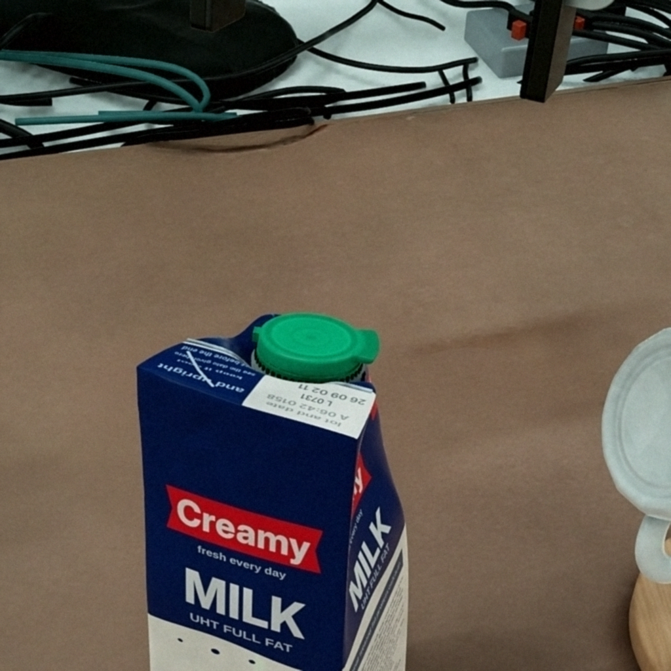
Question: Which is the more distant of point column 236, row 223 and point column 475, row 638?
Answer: point column 236, row 223

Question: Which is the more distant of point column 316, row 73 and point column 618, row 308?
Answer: point column 316, row 73

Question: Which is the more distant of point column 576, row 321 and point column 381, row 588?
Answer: point column 576, row 321

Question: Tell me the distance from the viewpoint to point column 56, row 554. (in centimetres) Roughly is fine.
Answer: 58 cm

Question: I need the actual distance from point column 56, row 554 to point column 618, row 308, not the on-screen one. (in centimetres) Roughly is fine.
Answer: 34 cm

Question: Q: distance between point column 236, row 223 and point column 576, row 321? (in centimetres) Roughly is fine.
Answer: 21 cm

